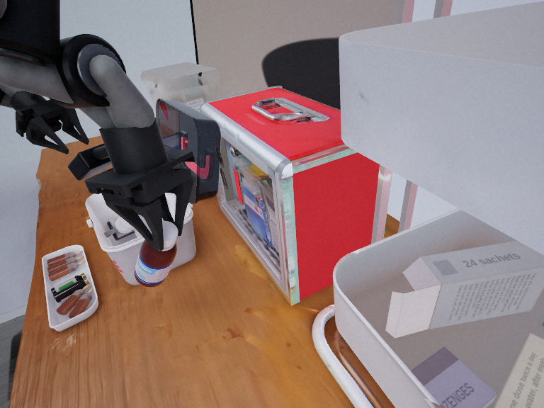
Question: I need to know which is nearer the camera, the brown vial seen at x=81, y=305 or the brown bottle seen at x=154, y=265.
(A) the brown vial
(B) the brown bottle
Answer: B

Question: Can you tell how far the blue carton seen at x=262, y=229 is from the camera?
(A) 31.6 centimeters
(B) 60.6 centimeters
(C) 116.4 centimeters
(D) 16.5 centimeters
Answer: B

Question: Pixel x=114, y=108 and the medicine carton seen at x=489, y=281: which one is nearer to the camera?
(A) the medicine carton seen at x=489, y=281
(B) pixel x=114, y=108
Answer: B

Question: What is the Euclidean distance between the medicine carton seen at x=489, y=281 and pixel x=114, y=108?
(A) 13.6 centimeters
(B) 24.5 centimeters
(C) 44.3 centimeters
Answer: C

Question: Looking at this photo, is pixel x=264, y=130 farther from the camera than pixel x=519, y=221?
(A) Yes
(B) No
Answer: A

